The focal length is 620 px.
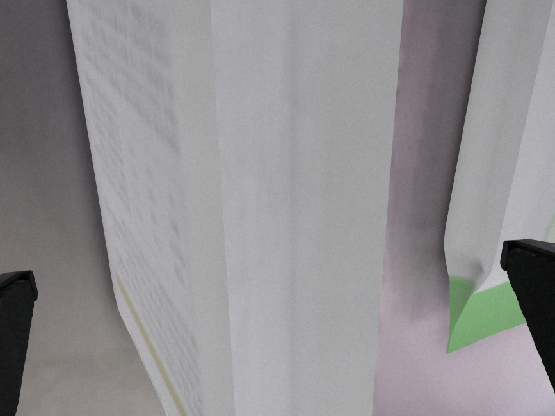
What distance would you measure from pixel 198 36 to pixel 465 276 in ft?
0.827

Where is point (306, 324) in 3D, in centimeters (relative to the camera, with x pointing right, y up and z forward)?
(0.6, -2.4, 12.6)

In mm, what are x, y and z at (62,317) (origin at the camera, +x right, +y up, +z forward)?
(-82, -42, 233)

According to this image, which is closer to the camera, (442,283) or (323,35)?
(323,35)

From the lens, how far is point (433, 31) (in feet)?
0.844

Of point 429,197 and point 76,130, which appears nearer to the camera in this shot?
point 76,130

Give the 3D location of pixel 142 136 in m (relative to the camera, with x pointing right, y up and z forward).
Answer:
(-0.030, 0.016, 0.136)

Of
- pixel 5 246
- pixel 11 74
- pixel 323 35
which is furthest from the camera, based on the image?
pixel 5 246

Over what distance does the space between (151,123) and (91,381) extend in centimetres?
16.2

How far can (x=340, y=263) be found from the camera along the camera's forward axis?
4.73 inches

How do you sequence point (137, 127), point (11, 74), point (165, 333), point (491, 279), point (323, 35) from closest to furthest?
point (323, 35) < point (137, 127) < point (165, 333) < point (11, 74) < point (491, 279)

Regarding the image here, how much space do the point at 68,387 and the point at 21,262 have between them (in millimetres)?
62

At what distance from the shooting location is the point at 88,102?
0.634 feet

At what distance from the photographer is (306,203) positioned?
11.3cm

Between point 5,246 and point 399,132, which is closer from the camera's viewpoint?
point 5,246

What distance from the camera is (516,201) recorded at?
27.2cm

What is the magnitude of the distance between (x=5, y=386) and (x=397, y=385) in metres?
0.288

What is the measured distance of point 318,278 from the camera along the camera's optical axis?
0.121m

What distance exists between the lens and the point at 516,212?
0.902 ft

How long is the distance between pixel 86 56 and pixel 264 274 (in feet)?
0.326

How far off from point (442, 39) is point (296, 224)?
17.6 cm

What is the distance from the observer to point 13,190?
0.205m

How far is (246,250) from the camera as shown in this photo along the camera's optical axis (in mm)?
107
